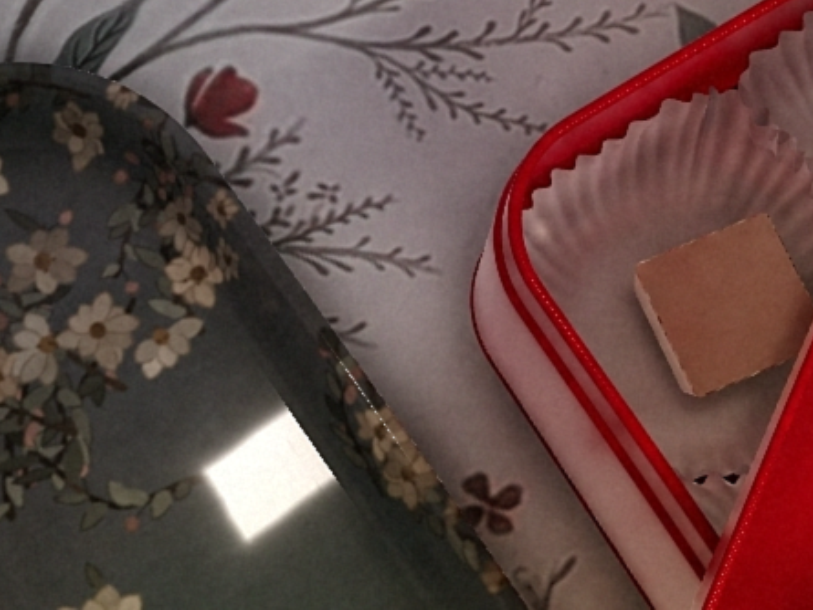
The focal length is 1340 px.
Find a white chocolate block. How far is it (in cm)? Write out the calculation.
Pixel: (724, 276)
Edges: (656, 336), (798, 275)
Size in the image = √((798 - 656)² + (336 - 275)²) = 155 px
Real size ≈ 2.8 cm
Depth = focal length × real size / size in the image = 1340 × 2.8 / 155 = 24.2 cm
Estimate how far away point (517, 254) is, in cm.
20.3
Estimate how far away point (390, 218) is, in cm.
26.8
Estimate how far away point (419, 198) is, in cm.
26.9
